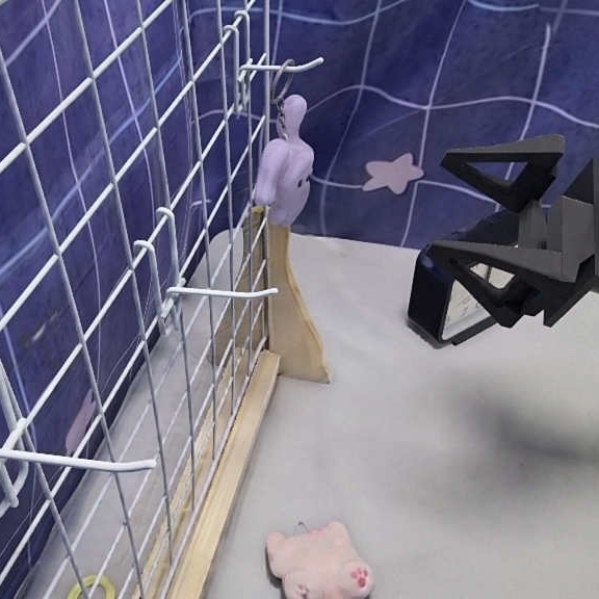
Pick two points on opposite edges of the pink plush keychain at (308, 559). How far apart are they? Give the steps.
Actual size ≈ 7.5 cm
Opposite edges: (268, 559), (362, 559)
Size in the image = 362 − 268 = 94 px
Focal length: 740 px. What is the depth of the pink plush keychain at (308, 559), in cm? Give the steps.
Distance from the camera = focal length × actual size / size in the image = 740 × 7.5 / 94 = 59.0 cm
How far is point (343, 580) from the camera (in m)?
0.559
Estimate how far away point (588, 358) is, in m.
0.786
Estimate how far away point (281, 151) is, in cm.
47.8
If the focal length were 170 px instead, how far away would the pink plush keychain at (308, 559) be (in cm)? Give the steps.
Distance from the camera = focal length × actual size / size in the image = 170 × 7.5 / 94 = 13.6 cm
